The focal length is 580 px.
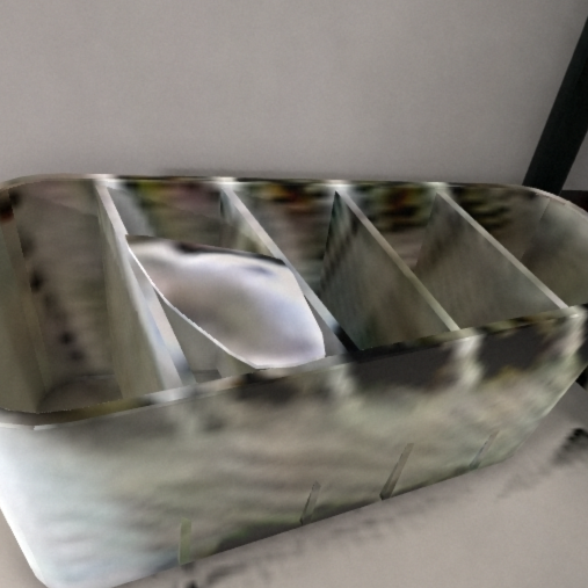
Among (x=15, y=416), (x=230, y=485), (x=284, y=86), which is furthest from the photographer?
(x=284, y=86)

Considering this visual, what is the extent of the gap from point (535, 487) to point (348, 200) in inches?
5.22

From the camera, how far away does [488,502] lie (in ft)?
0.716

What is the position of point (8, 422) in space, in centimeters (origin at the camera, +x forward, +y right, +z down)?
(11.1, -5.4, 2.4)

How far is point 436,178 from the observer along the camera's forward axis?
25.2 centimetres

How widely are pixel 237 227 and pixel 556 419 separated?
0.546 ft

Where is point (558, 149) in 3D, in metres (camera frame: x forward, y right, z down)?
(0.232, 0.105, -0.058)

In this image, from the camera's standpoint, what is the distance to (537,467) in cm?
23.3

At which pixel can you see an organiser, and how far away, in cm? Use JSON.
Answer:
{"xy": [130, 490], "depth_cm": 13.8}

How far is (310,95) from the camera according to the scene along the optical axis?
218mm

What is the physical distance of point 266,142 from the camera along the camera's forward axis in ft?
0.742

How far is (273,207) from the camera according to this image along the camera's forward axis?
0.201 metres

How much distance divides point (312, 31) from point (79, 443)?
0.516 feet

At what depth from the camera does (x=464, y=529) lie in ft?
0.684

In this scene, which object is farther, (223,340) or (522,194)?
(522,194)

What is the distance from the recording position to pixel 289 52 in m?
0.206

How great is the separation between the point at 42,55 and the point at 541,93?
18.9 centimetres

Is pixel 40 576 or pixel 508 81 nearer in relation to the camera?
pixel 40 576
